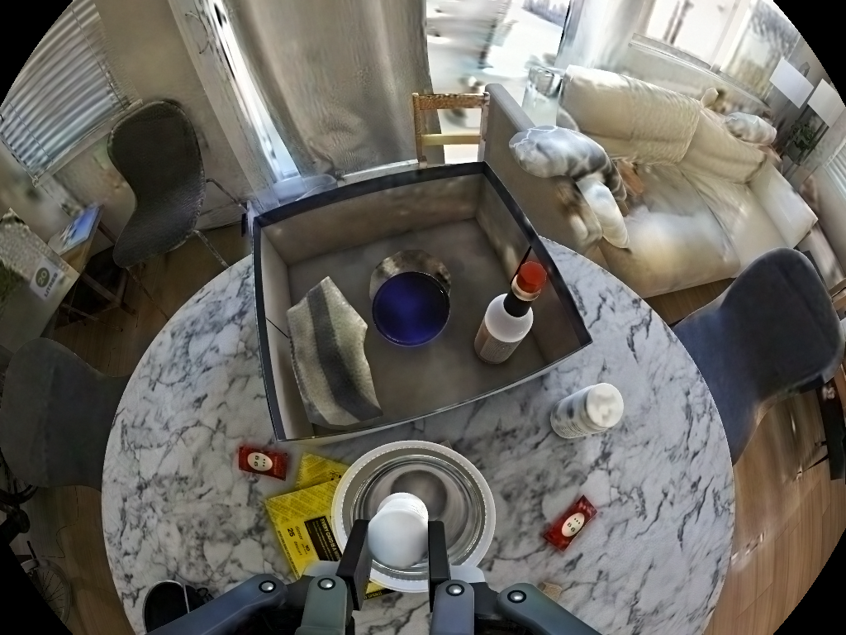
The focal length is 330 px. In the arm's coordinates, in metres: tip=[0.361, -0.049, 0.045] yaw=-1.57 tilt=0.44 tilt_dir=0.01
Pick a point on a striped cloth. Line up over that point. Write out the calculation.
Striped cloth: at (335, 391)
Spot straight below the gripper: (407, 512)
Error right in the image ≈ -0.072 m
Error up in the image ≈ 0.093 m
Image right, in the arm's axes = (cos(yaw), sin(yaw)) = (cos(-1.57), sin(-1.57)) = (0.001, -1.000)
Image up, in the arm's axes = (-sin(yaw), cos(yaw)) = (1.000, 0.001)
Move = error right · image right + error up · image up = -0.072 · (0.001, -1.000) + 0.093 · (1.000, 0.001) = (0.093, 0.072) m
Target = tip + move = (0.361, -0.049) + (0.093, 0.072) = (0.454, 0.023) m
Distance to move = √(0.093² + 0.072²) = 0.118 m
Lined up before the move (within 0.02 m)? 0.118 ≥ 0.02, so no
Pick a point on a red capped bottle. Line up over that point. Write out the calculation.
Red capped bottle: at (515, 313)
Spot straight below the gripper: (407, 512)
Error right in the image ≈ 0.093 m
Error up in the image ≈ 0.159 m
Image right, in the arm's axes = (cos(yaw), sin(yaw)) = (cos(-1.57), sin(-1.57)) = (0.001, -1.000)
Image up, in the arm's axes = (-sin(yaw), cos(yaw)) = (1.000, 0.001)
Move = error right · image right + error up · image up = 0.093 · (0.001, -1.000) + 0.159 · (1.000, 0.001) = (0.159, -0.093) m
Target = tip + move = (0.361, -0.049) + (0.159, -0.093) = (0.520, -0.142) m
Distance to move = √(0.159² + (-0.093)²) = 0.184 m
Lined up before the move (within 0.02 m)? 0.184 ≥ 0.02, so no
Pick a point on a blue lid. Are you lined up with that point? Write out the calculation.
Blue lid: at (403, 298)
Spot straight below the gripper: (407, 512)
Error right in the image ≈ -0.014 m
Error up in the image ≈ 0.204 m
Image right, in the arm's axes = (cos(yaw), sin(yaw)) = (cos(-1.57), sin(-1.57)) = (0.001, -1.000)
Image up, in the arm's axes = (-sin(yaw), cos(yaw)) = (1.000, 0.001)
Move = error right · image right + error up · image up = -0.014 · (0.001, -1.000) + 0.204 · (1.000, 0.001) = (0.204, 0.014) m
Target = tip + move = (0.361, -0.049) + (0.204, 0.014) = (0.565, -0.035) m
Distance to move = √(0.204² + 0.014²) = 0.204 m
Lined up (within 0.02 m)? 0.204 ≥ 0.02, so no
